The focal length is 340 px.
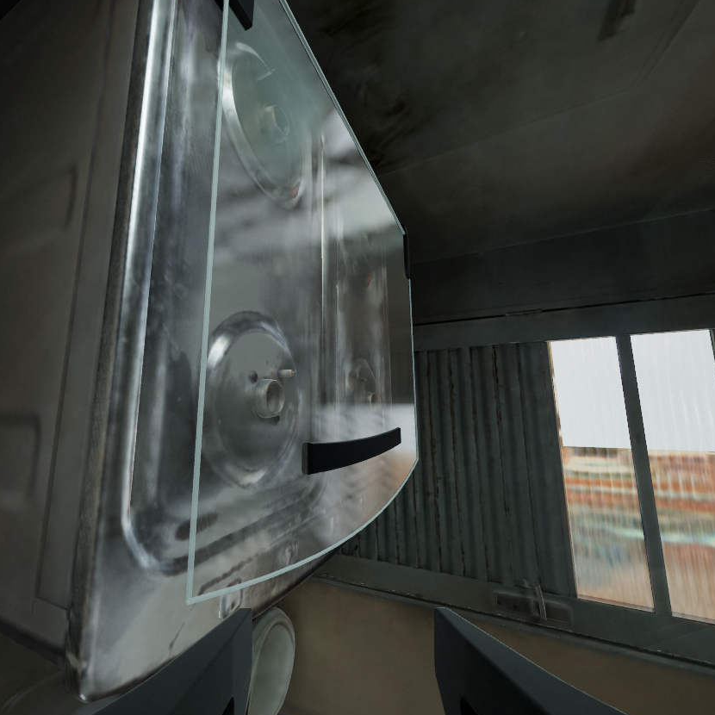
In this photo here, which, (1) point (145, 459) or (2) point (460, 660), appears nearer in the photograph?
(2) point (460, 660)

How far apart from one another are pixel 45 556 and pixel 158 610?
0.201 ft

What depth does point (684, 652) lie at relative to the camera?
0.822 metres

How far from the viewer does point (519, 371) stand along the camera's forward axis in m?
0.993

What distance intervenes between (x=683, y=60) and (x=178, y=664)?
799 millimetres

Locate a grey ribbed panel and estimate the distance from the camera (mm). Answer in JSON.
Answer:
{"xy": [487, 476], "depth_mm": 998}

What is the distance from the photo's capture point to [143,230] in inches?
6.52

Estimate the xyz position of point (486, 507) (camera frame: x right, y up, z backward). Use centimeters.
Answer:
(34.3, -41.2, -99.2)

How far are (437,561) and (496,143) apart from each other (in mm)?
1029

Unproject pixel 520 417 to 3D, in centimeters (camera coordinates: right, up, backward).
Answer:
(42.9, -16.0, -97.5)

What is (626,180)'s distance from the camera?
2.498 ft

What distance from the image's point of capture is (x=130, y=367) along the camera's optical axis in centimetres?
15.5

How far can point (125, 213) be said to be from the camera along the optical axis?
0.161m

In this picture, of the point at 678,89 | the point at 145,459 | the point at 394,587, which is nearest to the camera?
the point at 145,459

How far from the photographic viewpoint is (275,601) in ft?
0.829

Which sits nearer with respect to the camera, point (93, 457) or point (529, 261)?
point (93, 457)

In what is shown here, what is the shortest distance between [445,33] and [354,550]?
1.213 meters

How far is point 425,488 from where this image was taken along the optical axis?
3.416 ft
